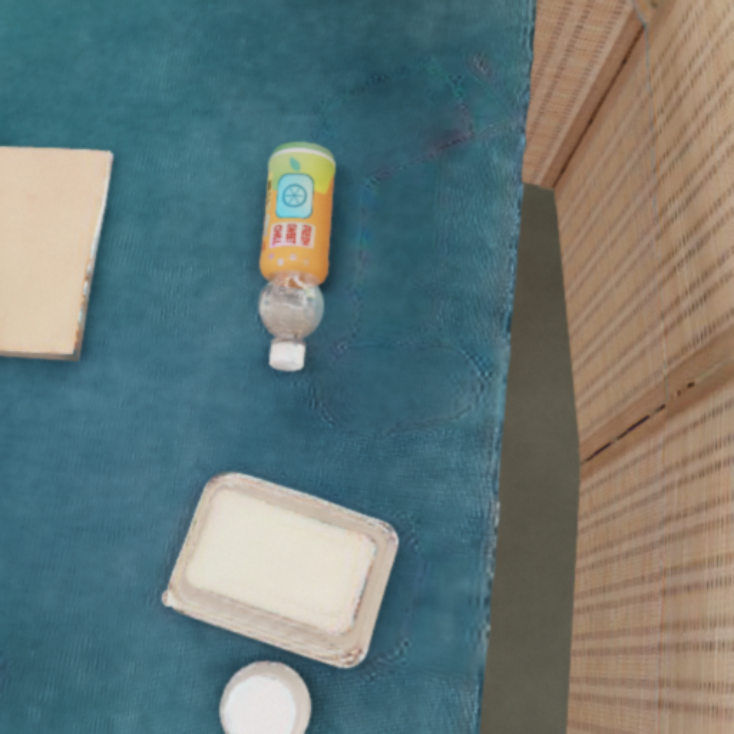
Operator: Please determine how far apart the orange juice bottle at (x=296, y=211) and the surface at (x=42, y=271) are.
Robot: 23.8 cm
Operator: distance from camera to the surface at (x=340, y=657)?
Robot: 80.3 cm
Operator: How far back from the lens is the orange juice bottle at (x=296, y=211)?
Robot: 86.1 cm
